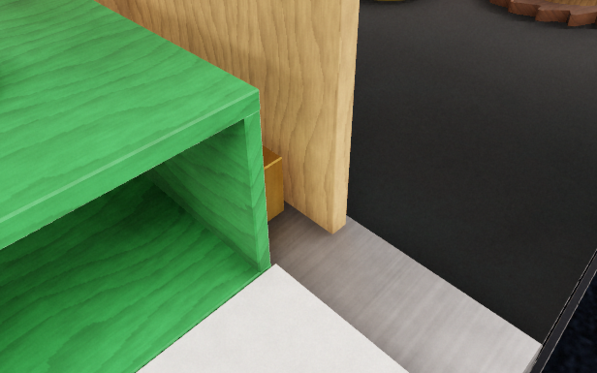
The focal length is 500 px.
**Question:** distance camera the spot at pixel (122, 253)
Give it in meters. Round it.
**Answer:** 0.13m.

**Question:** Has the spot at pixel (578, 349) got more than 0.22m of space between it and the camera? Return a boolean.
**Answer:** False

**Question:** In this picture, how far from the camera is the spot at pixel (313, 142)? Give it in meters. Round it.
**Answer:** 0.13m.

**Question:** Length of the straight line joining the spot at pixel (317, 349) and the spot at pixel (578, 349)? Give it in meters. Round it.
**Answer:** 0.07m.

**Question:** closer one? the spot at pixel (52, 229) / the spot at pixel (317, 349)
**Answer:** The spot at pixel (317, 349).

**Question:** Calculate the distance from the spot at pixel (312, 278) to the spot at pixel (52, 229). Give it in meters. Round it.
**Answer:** 0.07m.

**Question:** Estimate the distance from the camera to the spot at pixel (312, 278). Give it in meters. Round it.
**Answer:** 0.13m.

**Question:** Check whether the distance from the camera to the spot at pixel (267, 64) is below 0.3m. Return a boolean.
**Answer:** True

